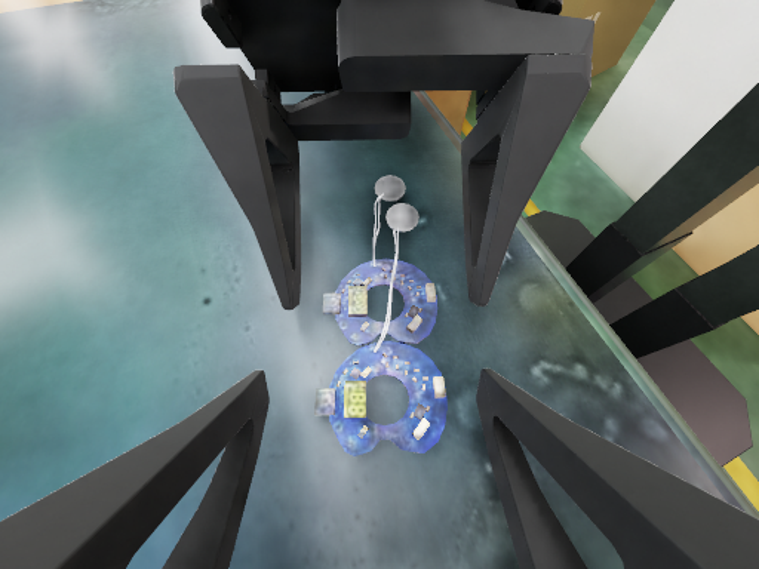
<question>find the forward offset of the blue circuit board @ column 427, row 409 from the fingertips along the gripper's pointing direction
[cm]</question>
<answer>1.1 centimeters more.</answer>
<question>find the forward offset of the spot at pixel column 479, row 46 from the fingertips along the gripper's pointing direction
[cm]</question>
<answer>2.4 centimeters more.</answer>
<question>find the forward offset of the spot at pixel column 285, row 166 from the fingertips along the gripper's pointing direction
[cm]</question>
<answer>6.6 centimeters more.</answer>
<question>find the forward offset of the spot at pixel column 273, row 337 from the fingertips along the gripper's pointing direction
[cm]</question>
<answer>3.9 centimeters more.</answer>
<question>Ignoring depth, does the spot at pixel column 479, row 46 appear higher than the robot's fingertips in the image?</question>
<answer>Yes.</answer>
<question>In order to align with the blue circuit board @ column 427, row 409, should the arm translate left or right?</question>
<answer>That's right.</answer>
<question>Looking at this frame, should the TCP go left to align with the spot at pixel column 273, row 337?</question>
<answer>Yes.</answer>
